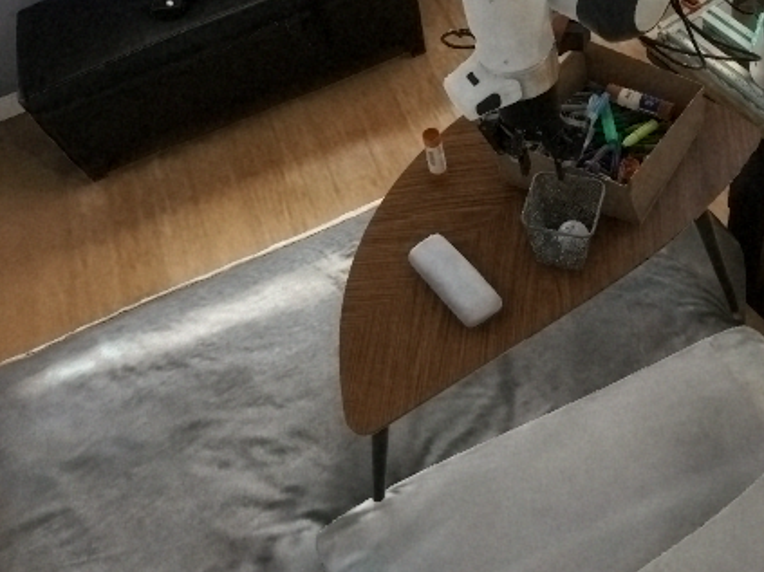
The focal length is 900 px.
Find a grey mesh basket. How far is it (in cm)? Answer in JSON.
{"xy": [551, 249], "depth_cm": 129.5}
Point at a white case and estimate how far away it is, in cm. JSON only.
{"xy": [427, 255], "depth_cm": 128.7}
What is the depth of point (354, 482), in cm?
163.4
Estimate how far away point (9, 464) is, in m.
1.843
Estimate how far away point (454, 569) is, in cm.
138.1
